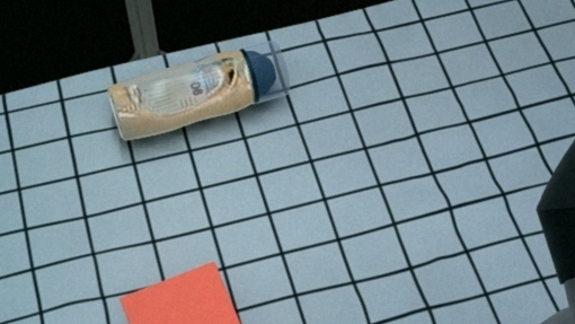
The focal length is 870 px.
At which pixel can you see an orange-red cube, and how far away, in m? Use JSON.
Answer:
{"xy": [193, 304], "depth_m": 0.572}

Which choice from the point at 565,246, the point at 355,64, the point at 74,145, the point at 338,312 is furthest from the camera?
the point at 355,64

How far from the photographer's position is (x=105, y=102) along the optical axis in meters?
0.73

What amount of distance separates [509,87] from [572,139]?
0.227 ft

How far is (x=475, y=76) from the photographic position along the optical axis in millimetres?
753

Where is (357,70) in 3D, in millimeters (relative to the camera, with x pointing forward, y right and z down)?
(752, 61, -79)

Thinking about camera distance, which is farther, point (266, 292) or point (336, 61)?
point (336, 61)

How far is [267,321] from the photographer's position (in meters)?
0.64

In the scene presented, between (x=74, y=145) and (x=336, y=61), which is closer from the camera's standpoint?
(x=74, y=145)

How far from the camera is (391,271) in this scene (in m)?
0.66

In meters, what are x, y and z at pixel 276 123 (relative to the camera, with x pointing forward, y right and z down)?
(0.723, -0.009, -0.032)

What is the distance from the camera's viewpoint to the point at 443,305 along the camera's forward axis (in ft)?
2.14

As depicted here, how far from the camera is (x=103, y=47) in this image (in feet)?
4.59

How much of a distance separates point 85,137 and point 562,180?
512 mm

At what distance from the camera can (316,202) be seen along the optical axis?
2.262 ft

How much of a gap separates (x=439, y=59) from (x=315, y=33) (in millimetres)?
111

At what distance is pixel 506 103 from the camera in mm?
741

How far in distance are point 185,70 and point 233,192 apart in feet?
0.34

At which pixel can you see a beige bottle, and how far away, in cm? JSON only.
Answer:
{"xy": [156, 98], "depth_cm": 67.5}
